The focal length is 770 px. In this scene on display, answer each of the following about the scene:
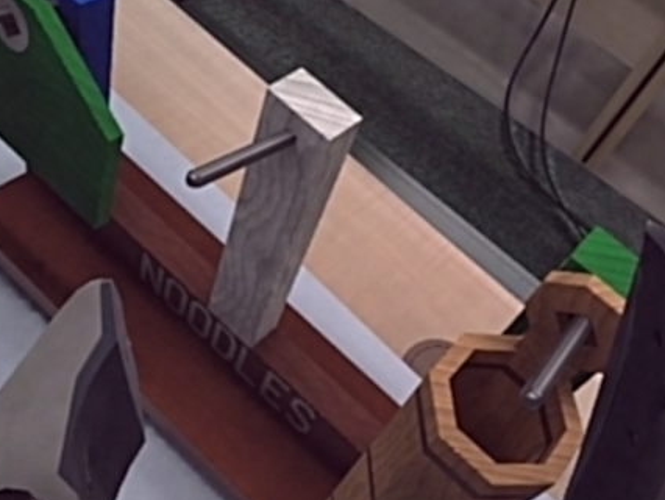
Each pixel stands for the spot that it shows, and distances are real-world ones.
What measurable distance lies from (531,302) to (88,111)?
0.542 feet

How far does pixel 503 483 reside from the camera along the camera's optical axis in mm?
188

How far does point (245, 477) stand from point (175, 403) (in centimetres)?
4.4

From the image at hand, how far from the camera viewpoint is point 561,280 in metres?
0.188

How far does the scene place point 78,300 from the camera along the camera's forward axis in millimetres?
107

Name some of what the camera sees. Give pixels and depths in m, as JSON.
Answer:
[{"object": "green sign", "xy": [81, 153], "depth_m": 0.284}]

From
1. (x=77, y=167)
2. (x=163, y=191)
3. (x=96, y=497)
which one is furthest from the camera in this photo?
(x=163, y=191)

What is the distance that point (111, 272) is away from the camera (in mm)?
364

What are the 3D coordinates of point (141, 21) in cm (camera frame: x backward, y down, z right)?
(-52.3, -15.4, -12.9)

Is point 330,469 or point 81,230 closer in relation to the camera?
point 330,469

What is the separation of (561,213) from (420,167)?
0.285 m

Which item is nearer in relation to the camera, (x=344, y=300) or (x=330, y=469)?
(x=330, y=469)

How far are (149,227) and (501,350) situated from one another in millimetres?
194

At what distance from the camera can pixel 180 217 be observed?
0.392 meters

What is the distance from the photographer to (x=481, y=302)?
0.460m

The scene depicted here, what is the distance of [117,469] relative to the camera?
107 mm

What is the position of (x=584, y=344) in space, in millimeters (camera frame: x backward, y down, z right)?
(-194, 24, 65)

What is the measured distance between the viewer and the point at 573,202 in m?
1.460
